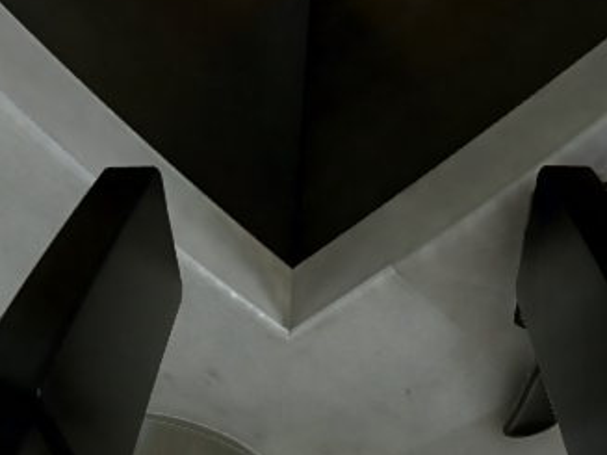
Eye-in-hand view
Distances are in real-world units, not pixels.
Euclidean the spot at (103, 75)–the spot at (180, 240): 0.094 m.
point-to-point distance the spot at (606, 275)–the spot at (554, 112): 0.129 m.
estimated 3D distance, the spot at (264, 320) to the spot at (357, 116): 0.165 m.
